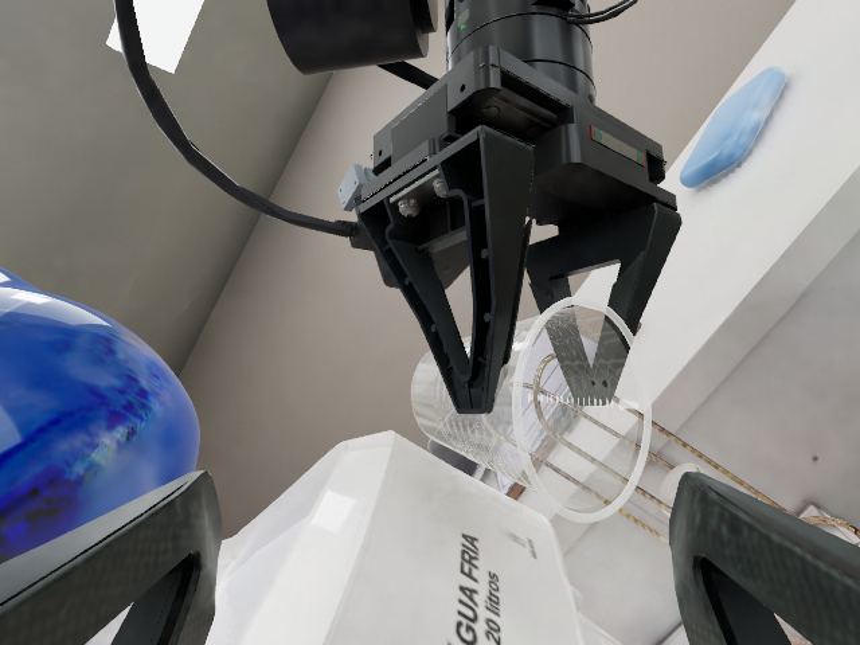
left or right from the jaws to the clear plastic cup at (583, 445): right
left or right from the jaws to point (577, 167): right
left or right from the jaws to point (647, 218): right
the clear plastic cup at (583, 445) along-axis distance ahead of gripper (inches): 3.6
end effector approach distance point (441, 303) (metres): 0.094
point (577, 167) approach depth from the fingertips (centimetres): 9.9
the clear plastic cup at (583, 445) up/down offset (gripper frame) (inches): down: 2.2
